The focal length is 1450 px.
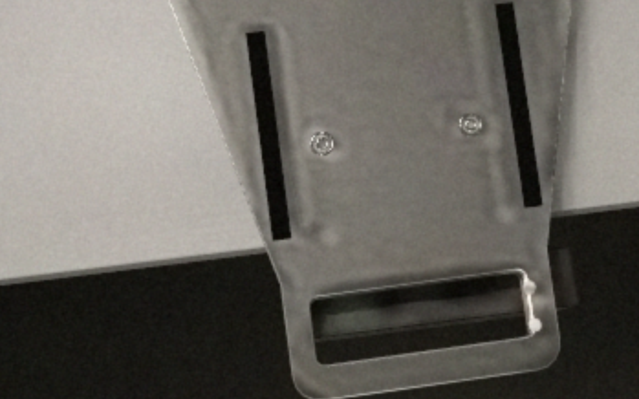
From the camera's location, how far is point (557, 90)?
2.139 ft

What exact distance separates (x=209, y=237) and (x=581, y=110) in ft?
0.596

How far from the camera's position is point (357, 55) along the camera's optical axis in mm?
655

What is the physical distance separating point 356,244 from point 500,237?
0.065 m

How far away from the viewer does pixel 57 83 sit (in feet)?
2.215

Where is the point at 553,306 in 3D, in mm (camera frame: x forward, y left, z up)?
(640, -104, -48)

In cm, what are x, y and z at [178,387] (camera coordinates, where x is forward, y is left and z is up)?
(130.8, 12.5, -16.7)

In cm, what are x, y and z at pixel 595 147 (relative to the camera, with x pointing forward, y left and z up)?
(67.0, -12.9, 2.4)

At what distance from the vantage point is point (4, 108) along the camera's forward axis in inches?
26.53

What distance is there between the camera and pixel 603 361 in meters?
1.308

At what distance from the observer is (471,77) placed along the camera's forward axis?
0.653 meters

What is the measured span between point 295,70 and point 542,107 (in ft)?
0.369

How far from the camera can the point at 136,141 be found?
2.203 ft

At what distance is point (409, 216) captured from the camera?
0.646m

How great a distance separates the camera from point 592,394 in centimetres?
130.4
